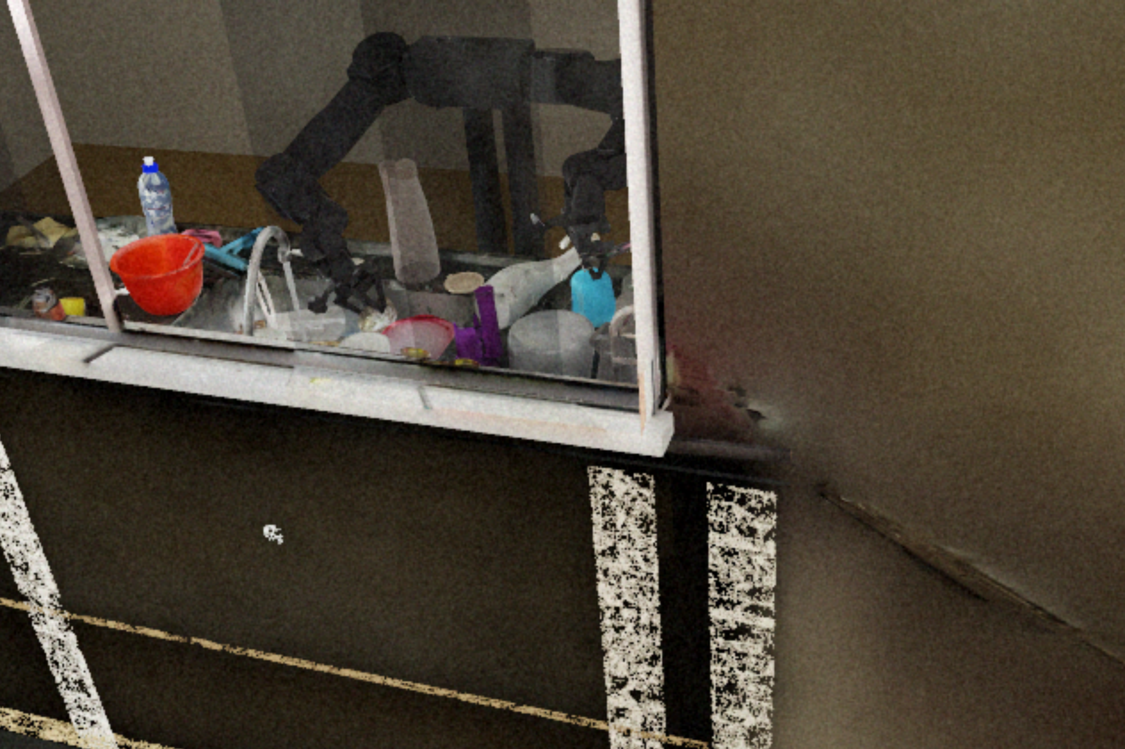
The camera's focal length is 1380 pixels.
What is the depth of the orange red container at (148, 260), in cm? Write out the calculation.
Real size ≈ 15.6 cm
Edges: (119, 274), (202, 274)
Apparent size = 202 − 119 = 83 px
Depth = focal length × real size / apparent size = 1380 × 15.6 / 83 = 259.4 cm
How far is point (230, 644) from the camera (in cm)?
280.7
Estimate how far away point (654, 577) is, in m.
2.295
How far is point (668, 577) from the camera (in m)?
2.284
